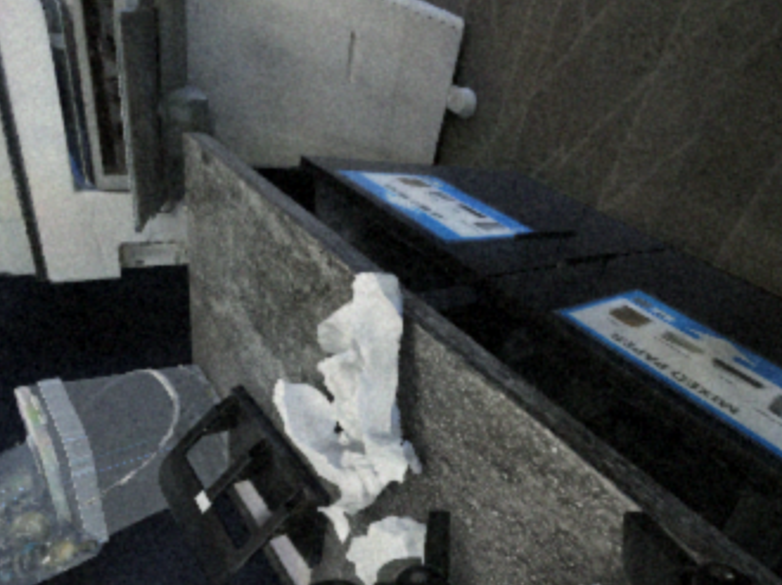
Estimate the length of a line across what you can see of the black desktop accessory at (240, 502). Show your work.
Real size ≈ 18.5 cm
Edge pixels: (188, 544), (298, 457)
Apparent size = √((298 - 188)² + (544 - 457)²) = 140 px
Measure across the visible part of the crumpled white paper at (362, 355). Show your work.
Real size ≈ 16.7 cm
Edge pixels: (354, 282), (375, 470)
Apparent size = √((375 - 354)² + (470 - 282)²) = 189 px
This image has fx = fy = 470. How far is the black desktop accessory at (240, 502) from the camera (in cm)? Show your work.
Depth = focal length × real size / apparent size = 470 × 18.5 / 140 = 62.1 cm
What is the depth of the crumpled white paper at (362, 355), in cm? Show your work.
Depth = focal length × real size / apparent size = 470 × 16.7 / 189 = 41.5 cm
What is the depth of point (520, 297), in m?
0.565
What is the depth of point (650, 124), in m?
1.051
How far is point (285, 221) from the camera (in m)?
0.540
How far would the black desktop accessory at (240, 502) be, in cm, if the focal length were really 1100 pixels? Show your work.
Depth = focal length × real size / apparent size = 1100 × 18.5 / 140 = 145.4 cm
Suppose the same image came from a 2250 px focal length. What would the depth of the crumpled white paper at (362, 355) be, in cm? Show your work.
Depth = focal length × real size / apparent size = 2250 × 16.7 / 189 = 198.8 cm
